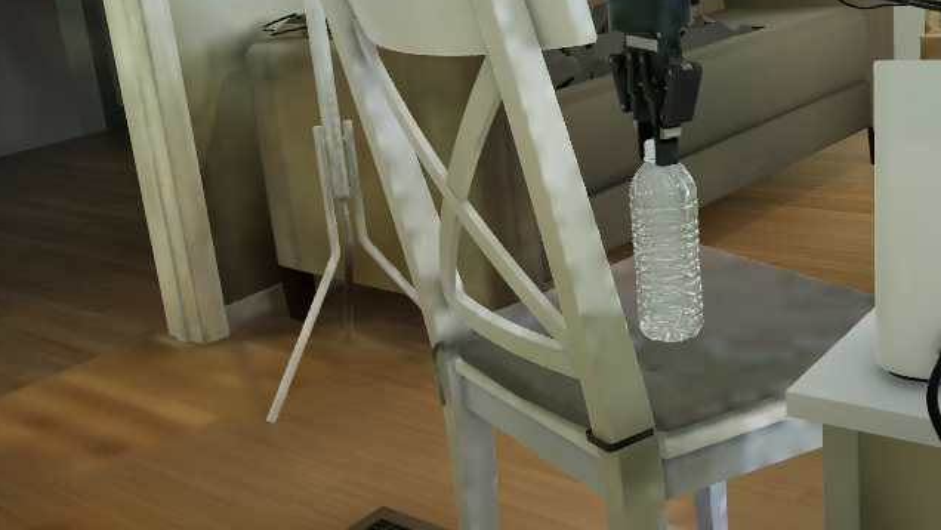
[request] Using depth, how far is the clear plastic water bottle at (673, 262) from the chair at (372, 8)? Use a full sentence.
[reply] The real-world distance between the clear plastic water bottle at (673, 262) and the chair at (372, 8) is approximately 15 inches.
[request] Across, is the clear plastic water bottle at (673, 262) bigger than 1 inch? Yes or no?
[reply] Yes
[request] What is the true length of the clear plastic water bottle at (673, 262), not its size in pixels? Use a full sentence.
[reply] The longest side of the clear plastic water bottle at (673, 262) is approximately 7 inches.
